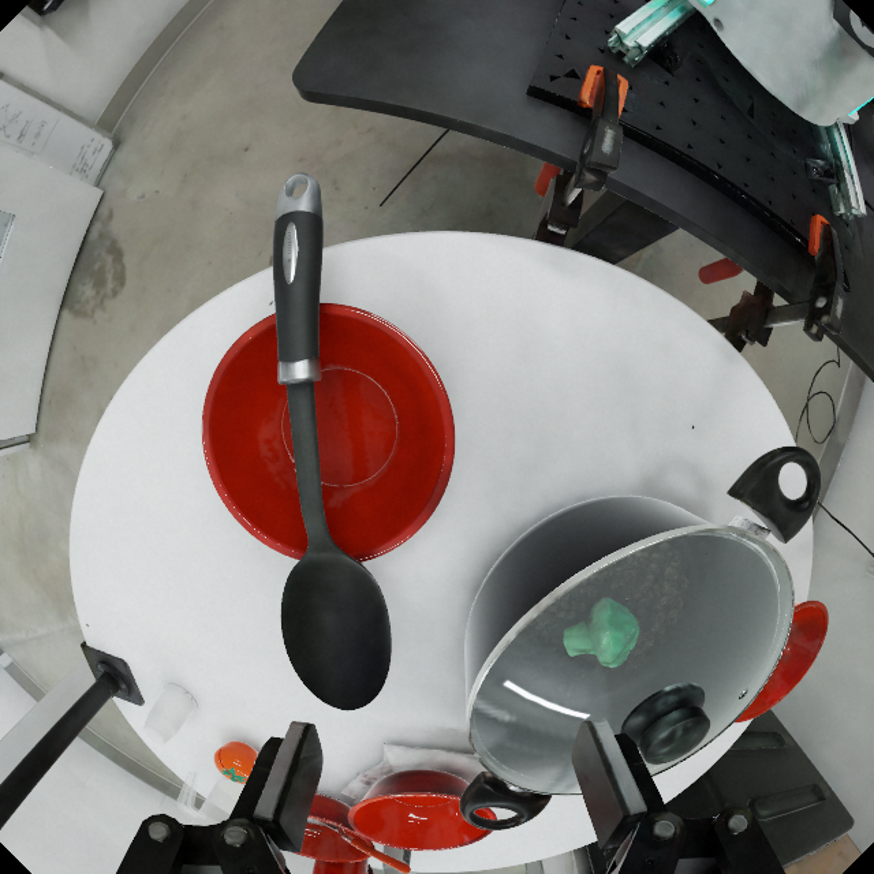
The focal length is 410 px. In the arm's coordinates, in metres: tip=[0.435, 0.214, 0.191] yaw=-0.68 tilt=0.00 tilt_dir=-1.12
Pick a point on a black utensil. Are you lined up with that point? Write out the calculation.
Black utensil: at (331, 613)
Spot straight below the gripper: (440, 512)
Offset right in the image: about -0.074 m
Offset up in the image: about -0.053 m
Image right, in the arm's axes = (cos(yaw), sin(yaw)) = (cos(-0.68), sin(-0.68)) = (0.778, -0.629)
Image up, in the arm's axes = (-sin(yaw), cos(yaw)) = (0.629, 0.778)
Move = offset right * image right + offset up * image up = -0.074 * (0.778, -0.629) + (-0.053) * (0.629, 0.778) = (-0.091, 0.005) m
Target = tip + move = (0.435, 0.214) + (-0.091, 0.005) = (0.344, 0.219) m
Distance to move = sqrt((-0.091)^2 + 0.005^2) = 0.091 m
Lined up (within 0.02 m)? 0.091 >= 0.02, so no
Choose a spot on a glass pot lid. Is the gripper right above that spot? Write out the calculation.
Glass pot lid: at (695, 630)
Spot straight below the gripper: (440, 512)
Offset right in the image: about 0.141 m
Offset up in the image: about -0.030 m
Image right, in the arm's axes = (cos(yaw), sin(yaw)) = (cos(-0.68), sin(-0.68)) = (0.778, -0.629)
Image up, in the arm's axes = (-sin(yaw), cos(yaw)) = (0.629, 0.778)
Move = offset right * image right + offset up * image up = 0.141 * (0.778, -0.629) + (-0.030) * (0.629, 0.778) = (0.091, -0.112) m
Target = tip + move = (0.435, 0.214) + (0.091, -0.112) = (0.526, 0.102) m
Distance to move = sqrt(0.091^2 + (-0.112)^2) = 0.144 m
Lined up (within 0.02 m)? 0.144 >= 0.02, so no
